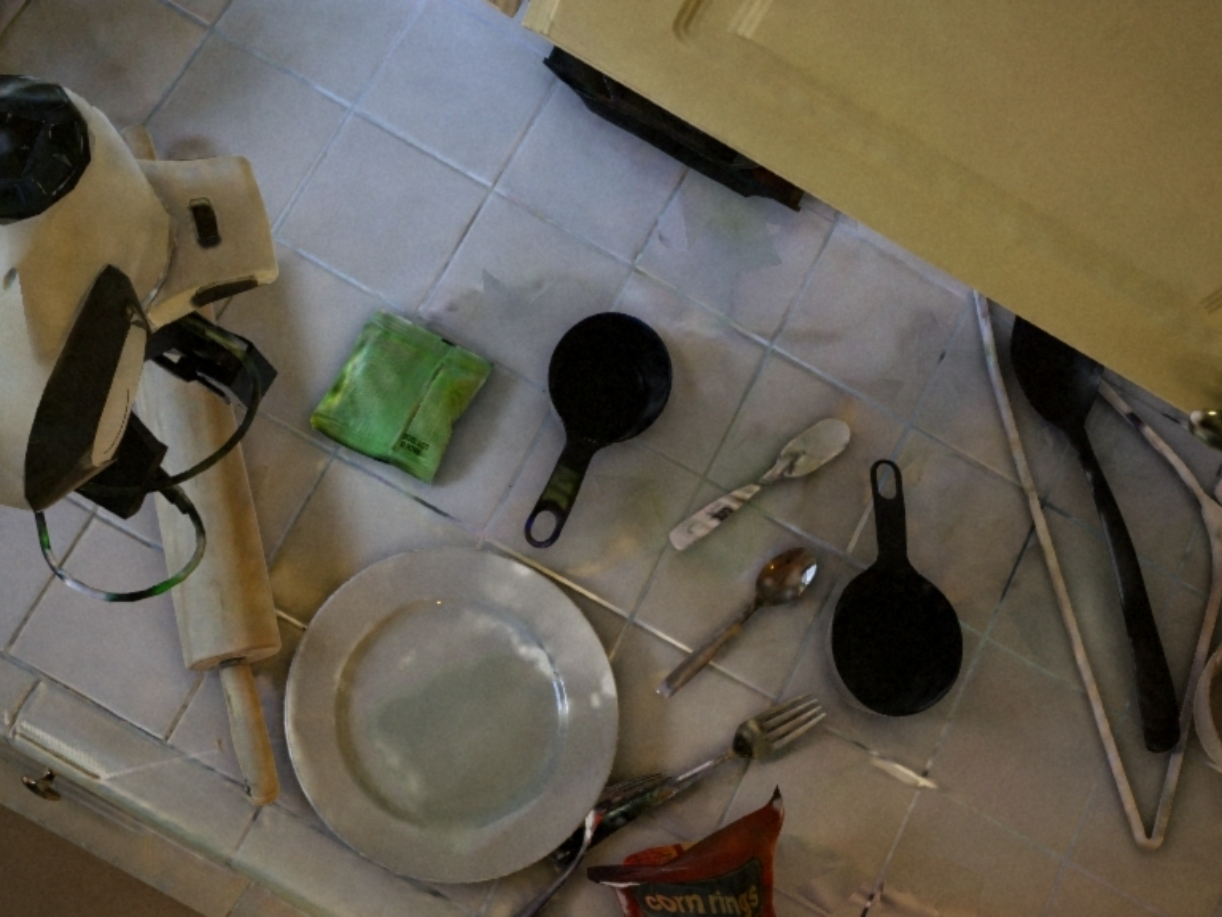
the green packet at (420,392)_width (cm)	8
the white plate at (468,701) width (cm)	21
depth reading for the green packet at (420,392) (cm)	125
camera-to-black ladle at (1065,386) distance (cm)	137
